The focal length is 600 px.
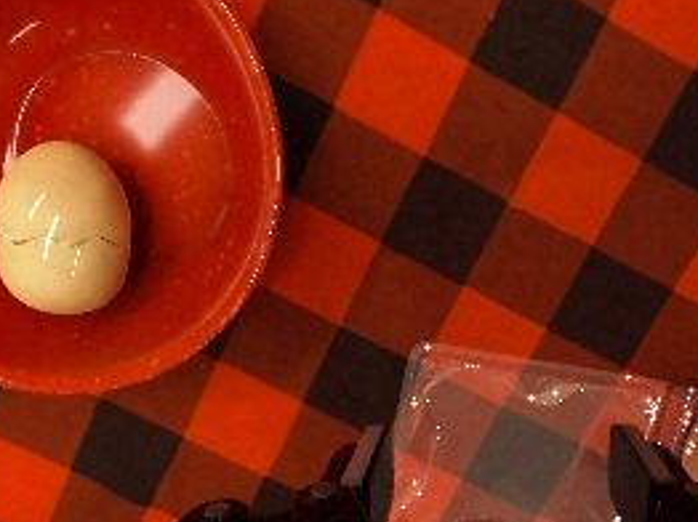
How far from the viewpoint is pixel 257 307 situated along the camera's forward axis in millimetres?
279

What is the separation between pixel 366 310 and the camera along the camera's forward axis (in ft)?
0.882

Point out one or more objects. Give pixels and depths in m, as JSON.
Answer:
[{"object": "egg", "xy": [67, 214], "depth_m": 0.244}]

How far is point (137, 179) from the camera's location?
0.921 ft

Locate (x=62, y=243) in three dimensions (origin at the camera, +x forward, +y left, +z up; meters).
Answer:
(0.245, 0.096, 0.003)

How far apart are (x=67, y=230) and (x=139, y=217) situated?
0.041 metres

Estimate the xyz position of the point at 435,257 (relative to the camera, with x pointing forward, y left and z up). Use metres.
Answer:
(0.260, -0.041, 0.000)

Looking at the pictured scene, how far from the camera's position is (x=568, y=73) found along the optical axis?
241 millimetres

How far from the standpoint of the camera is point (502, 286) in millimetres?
255

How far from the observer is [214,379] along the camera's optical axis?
0.940 ft

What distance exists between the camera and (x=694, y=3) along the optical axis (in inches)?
8.98

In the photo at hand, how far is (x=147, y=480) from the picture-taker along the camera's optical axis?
0.979ft
